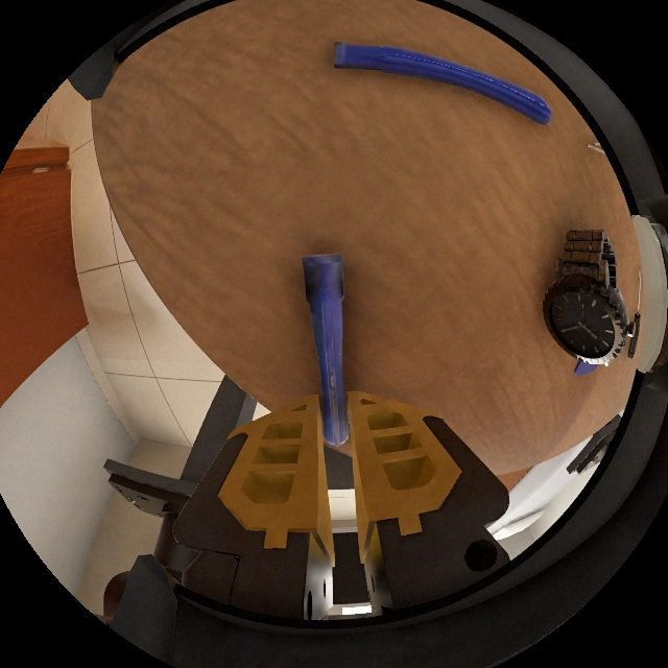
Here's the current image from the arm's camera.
1. I'd like to know the distance between point (256, 470) and the wristwatch located at (589, 270). Report lengths in inches. Just the number.
4.7
2. I'd like to know the distance between point (310, 362) and point (266, 355). Report lengths in inches. Just the number.
0.7
3. I'd like to know the distance between point (321, 246) and point (269, 360). Report lengths in inches. Just the number.
1.9
4. I'd like to know the distance between point (496, 161) and point (510, 287). Report lengths in inches. Just the number.
1.9
5. I'd like the distance from the camera to point (266, 355). Report lengths in inches. Just the number.
3.7
6. distance from camera to the wristwatch located at (589, 270) (inches)? Just the number.
2.2
